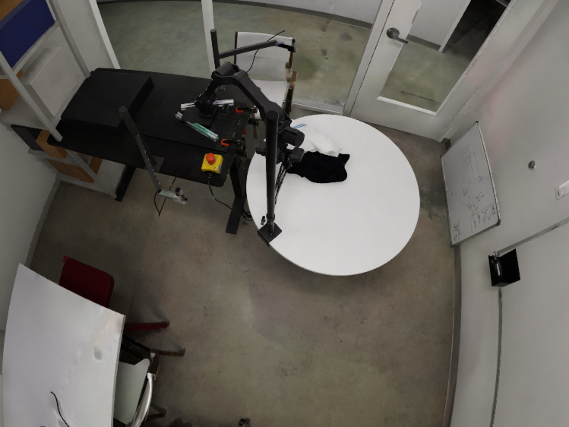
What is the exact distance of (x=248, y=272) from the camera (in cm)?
190.6

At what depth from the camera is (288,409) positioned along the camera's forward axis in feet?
5.190

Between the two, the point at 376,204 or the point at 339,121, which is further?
the point at 339,121

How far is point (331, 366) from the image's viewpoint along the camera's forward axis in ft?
5.577

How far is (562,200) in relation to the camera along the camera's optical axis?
3.181 feet

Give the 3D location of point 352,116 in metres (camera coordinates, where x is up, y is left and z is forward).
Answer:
(0.871, -0.606, 2.416)

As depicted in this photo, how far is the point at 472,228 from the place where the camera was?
70.48 inches

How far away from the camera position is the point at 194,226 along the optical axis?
78.52 inches

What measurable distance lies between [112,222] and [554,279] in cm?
286.5

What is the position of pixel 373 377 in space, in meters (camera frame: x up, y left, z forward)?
(-1.139, -0.565, 1.672)

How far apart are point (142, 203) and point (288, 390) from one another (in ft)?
5.503

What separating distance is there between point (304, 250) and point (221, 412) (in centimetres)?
129.0

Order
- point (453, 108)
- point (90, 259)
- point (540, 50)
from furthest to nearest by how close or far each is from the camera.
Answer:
1. point (453, 108)
2. point (90, 259)
3. point (540, 50)

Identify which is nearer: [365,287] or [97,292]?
[97,292]

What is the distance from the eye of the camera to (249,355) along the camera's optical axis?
1707 millimetres

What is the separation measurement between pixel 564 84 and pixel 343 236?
1.554 metres

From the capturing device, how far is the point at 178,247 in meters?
1.933

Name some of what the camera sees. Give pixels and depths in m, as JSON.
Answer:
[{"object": "black stand", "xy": [270, 162], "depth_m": 0.717}]
